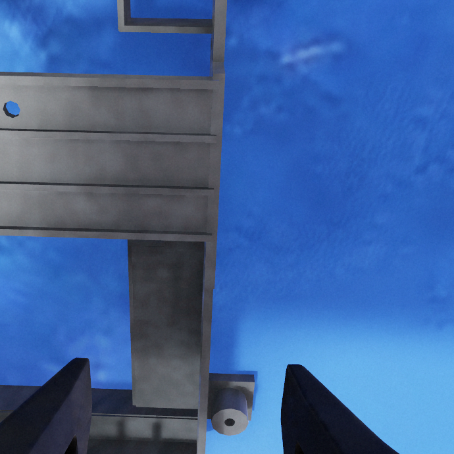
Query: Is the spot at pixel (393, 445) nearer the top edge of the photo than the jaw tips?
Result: no
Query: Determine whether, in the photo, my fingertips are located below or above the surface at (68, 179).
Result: below
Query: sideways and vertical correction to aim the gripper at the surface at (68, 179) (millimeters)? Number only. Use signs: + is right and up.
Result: -22, 41
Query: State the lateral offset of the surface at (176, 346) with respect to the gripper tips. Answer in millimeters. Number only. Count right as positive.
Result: -3
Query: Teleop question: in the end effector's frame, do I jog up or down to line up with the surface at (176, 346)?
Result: down
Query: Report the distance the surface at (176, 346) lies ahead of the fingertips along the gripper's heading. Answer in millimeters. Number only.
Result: 30
